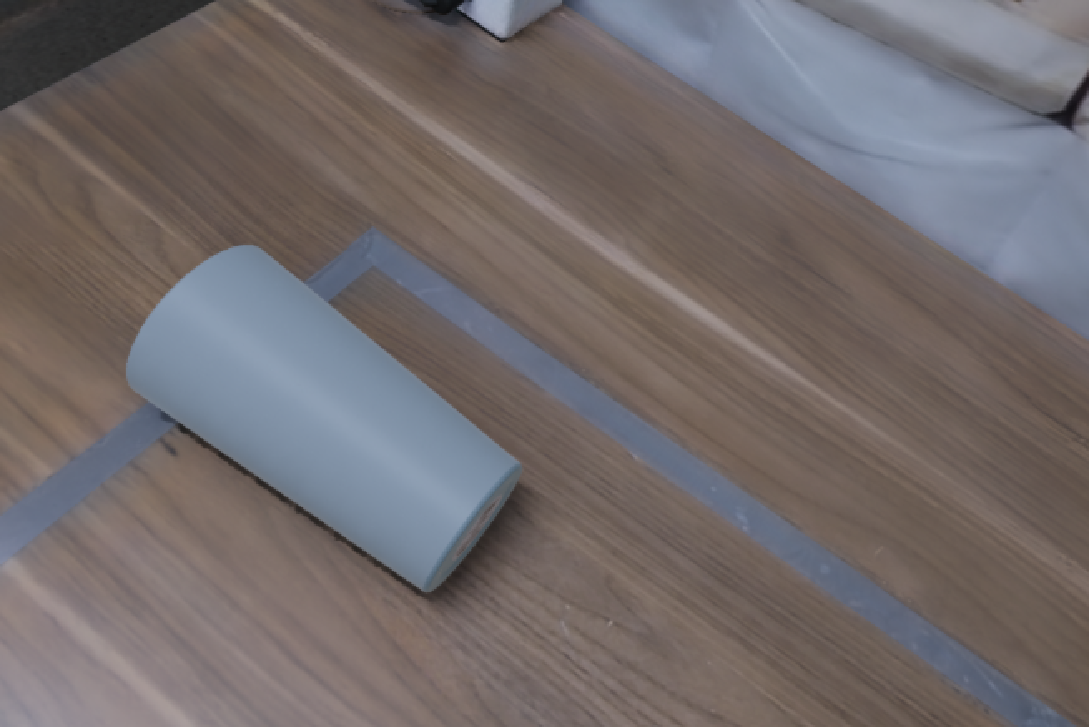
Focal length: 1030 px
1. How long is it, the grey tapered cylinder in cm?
18cm
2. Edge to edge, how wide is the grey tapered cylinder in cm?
8cm
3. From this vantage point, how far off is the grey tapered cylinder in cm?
45cm
